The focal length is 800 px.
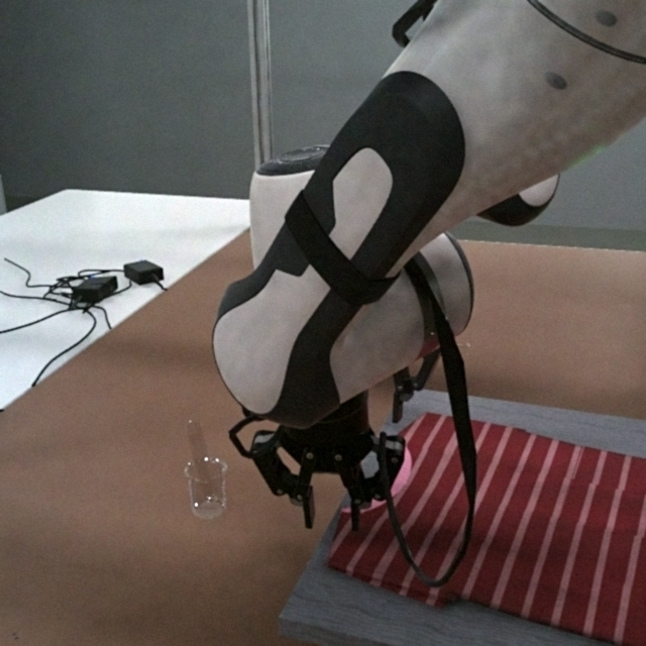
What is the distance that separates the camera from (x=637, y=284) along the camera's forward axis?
5.448 ft

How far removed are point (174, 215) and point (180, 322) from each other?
809 mm

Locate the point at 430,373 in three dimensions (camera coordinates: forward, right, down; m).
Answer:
(0.893, 0.120, 0.057)

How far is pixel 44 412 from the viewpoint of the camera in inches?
46.94

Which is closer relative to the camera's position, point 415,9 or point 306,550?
point 415,9

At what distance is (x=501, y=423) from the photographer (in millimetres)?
995

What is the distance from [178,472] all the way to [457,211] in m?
0.759

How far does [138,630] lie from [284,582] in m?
0.154

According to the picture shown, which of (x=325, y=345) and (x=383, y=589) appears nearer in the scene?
(x=325, y=345)

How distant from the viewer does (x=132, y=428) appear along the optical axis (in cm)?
114.4

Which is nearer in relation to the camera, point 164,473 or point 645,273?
point 164,473

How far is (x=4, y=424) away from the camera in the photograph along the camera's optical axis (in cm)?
116.1

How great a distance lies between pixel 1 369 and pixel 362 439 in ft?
2.852

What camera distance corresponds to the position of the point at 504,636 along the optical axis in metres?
0.669

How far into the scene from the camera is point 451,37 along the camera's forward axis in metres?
0.335

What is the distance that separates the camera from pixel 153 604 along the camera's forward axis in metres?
0.815

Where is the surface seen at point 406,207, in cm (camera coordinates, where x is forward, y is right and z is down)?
(35.4, 3.7, -5.1)

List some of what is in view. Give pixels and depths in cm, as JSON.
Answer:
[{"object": "clear beaker", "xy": [207, 495], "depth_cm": 92.8}, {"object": "clear cylinder", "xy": [198, 445], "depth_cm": 87.5}]
